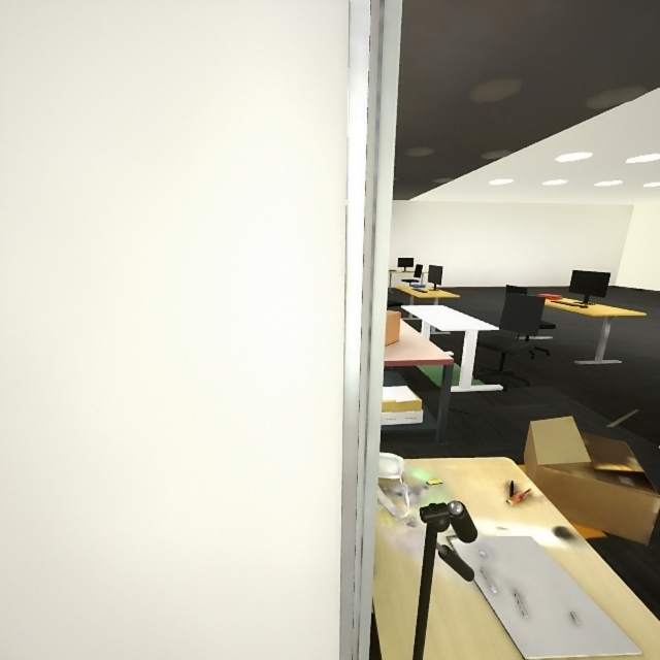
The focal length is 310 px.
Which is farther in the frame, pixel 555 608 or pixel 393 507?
pixel 393 507

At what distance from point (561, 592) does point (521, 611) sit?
5.34 inches

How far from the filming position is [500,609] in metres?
0.75

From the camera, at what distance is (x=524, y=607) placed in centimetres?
75.0

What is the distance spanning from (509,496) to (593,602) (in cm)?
34.6

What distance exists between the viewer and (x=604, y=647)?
0.68 m

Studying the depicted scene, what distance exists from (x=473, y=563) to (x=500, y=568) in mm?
69

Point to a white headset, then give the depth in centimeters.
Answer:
(390, 468), 117.8 centimeters

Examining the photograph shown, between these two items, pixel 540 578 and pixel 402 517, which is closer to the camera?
pixel 540 578

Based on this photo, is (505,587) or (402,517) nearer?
(505,587)

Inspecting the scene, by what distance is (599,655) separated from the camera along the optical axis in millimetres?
671

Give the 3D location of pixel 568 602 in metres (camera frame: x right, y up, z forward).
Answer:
(0.596, -0.681, 0.769)

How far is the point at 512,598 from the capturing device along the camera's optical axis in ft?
2.55

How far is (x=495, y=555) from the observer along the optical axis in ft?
2.91

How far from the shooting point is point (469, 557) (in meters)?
0.88

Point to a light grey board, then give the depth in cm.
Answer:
[542,605], 76.2 cm

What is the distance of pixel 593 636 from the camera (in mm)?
701

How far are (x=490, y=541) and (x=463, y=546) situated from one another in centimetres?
8.8

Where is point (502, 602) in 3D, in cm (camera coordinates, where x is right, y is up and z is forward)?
(43.1, -68.0, 76.8)
